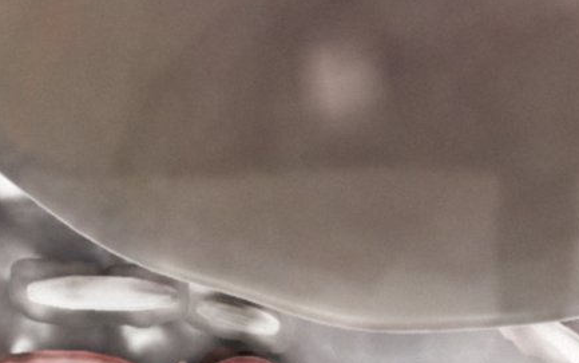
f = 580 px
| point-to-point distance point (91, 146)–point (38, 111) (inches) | 0.5 |
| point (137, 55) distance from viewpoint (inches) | 4.2 |
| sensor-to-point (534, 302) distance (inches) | 4.2 |
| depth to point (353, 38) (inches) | 4.3 |
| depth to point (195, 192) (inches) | 4.1 |
